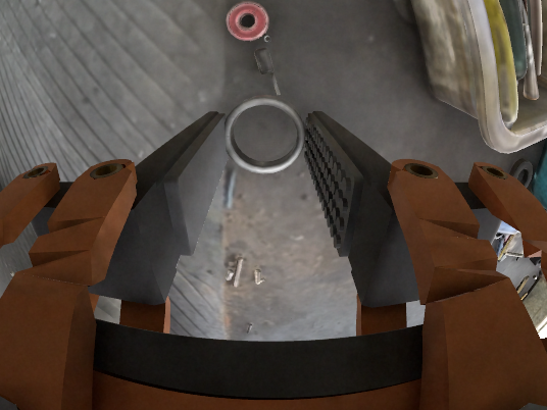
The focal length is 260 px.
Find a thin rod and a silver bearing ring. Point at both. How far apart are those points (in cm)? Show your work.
Thin rod: pixel (537, 68), depth ≈ 7.2 cm
Silver bearing ring: pixel (251, 166), depth ≈ 10.9 cm
Gap in the image plane ≈ 15.5 cm
Depth gap = 10.9 - 7.2 = 3.7 cm
Straight-line distance = √(gap in the image plane² + depth gap²) = √(15.5² + 3.7²) = 15.9 cm
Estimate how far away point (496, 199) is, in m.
0.030
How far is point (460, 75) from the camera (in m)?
0.080
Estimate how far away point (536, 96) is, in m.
0.075
